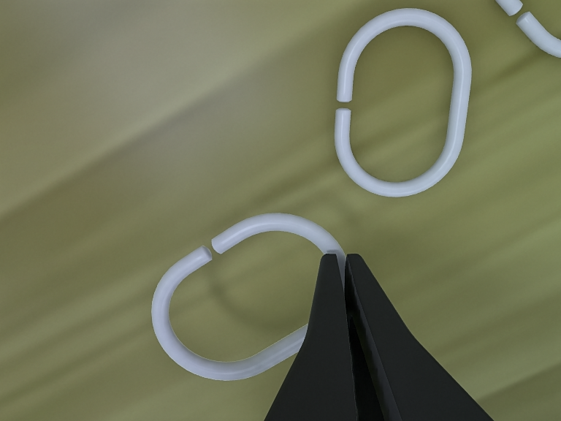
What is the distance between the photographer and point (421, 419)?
78 millimetres

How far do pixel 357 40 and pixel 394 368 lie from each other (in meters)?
0.096

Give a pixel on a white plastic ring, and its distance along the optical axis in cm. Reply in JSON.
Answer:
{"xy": [264, 362], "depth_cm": 14.0}

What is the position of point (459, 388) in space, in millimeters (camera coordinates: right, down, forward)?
(29, 29, 84)

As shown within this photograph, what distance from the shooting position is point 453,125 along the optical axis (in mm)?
155

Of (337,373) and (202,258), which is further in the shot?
(202,258)

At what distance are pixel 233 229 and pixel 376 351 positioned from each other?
0.164 feet

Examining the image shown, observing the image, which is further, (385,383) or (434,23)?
(434,23)

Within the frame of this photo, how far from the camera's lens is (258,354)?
14.1cm

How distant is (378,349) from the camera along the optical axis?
94 millimetres

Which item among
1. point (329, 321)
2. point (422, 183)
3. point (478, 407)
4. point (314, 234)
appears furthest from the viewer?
point (422, 183)

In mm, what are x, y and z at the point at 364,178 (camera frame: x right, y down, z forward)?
(26, -10, 159)

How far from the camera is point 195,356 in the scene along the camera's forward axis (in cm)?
14.2

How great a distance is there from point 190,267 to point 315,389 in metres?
0.057

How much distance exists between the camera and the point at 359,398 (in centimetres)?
11.7

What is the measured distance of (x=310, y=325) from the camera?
0.101 meters

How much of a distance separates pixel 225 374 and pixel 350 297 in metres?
0.044

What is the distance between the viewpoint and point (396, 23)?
0.483 feet
